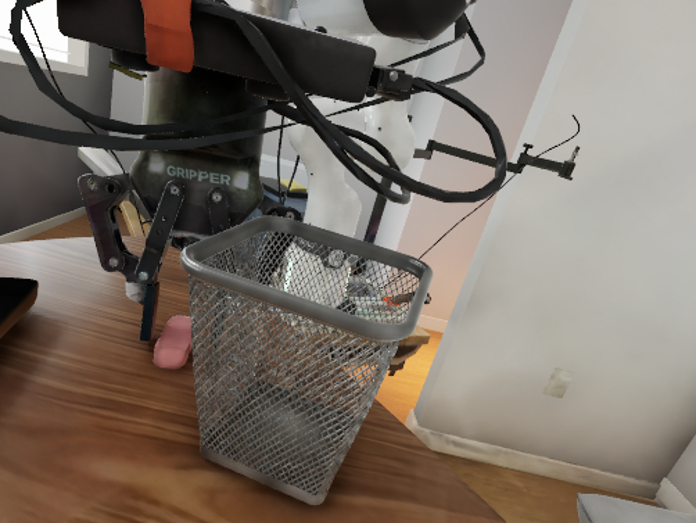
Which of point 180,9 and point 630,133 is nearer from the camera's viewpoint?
point 180,9

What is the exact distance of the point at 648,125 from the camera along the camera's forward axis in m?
1.638

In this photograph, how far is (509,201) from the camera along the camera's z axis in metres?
1.679

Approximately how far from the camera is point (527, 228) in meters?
1.708

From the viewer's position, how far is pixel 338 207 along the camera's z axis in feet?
3.005

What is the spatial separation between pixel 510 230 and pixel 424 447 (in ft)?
5.039

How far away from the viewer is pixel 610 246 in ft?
5.721

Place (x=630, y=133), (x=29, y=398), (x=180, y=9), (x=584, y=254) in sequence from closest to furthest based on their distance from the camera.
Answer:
(x=180, y=9)
(x=29, y=398)
(x=630, y=133)
(x=584, y=254)

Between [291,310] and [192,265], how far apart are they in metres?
0.043

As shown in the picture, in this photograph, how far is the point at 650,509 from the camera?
2.207 ft

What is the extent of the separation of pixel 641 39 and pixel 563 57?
0.723 feet

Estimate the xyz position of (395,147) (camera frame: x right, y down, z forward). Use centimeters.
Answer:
(8.5, -20.4, 91.0)

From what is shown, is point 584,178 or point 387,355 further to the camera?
point 584,178

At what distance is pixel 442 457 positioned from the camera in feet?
6.338

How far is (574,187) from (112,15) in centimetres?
171.5

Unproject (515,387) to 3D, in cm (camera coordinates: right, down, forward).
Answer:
(66.5, 51.8, 188.6)

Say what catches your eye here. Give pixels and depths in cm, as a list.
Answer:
- grey mesh penholder [311, 434]: 25.7 cm
- pink eraser [179, 350]: 29.1 cm

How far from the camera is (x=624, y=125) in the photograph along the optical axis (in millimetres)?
1633
